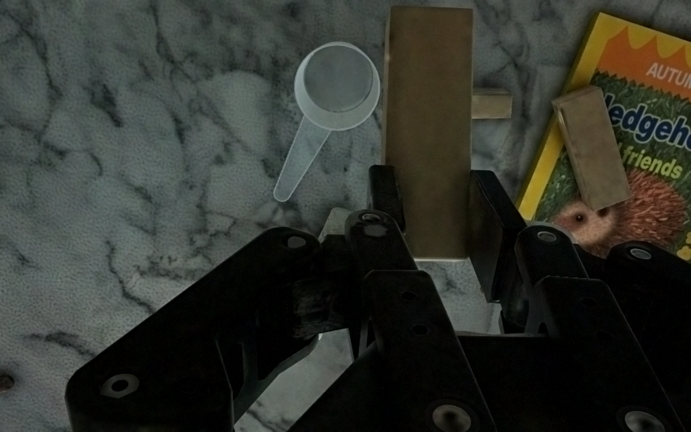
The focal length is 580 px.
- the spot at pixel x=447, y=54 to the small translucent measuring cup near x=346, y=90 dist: 196 mm
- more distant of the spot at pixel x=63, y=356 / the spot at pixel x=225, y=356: the spot at pixel x=63, y=356
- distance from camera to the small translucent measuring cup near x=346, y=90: 363 mm
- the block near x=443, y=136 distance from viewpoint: 169 mm
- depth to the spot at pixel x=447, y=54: 172 mm
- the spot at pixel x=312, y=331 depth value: 126 mm
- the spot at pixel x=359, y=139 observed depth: 376 mm
